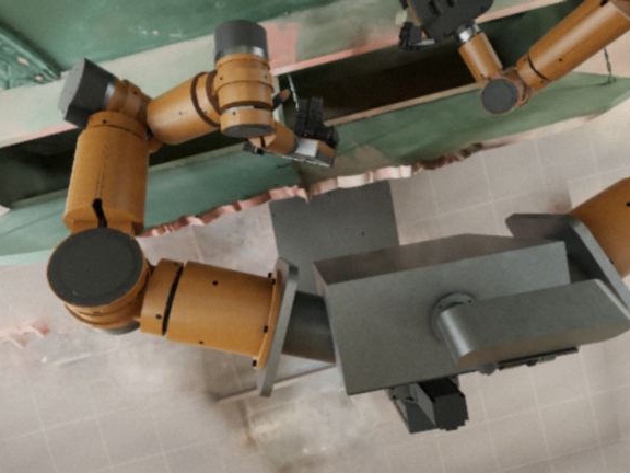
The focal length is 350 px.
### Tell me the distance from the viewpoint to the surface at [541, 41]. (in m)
About 0.688 m.

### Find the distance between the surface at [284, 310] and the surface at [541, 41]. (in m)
About 0.693 m.

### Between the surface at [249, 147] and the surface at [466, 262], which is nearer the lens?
The surface at [466, 262].

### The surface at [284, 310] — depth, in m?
About 0.499 m.

